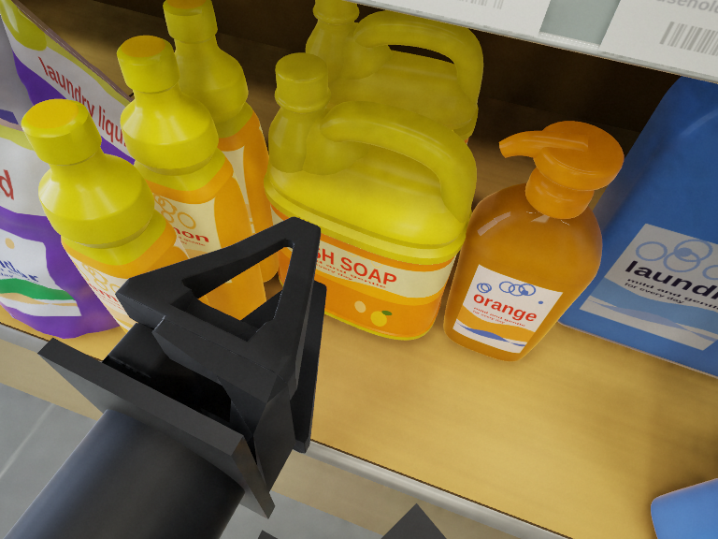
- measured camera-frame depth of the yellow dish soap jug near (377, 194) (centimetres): 30.3
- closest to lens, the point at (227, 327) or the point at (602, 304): point at (227, 327)
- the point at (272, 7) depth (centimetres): 63.7
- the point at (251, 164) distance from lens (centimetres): 32.9
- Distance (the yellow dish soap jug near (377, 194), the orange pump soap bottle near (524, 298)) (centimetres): 12.4
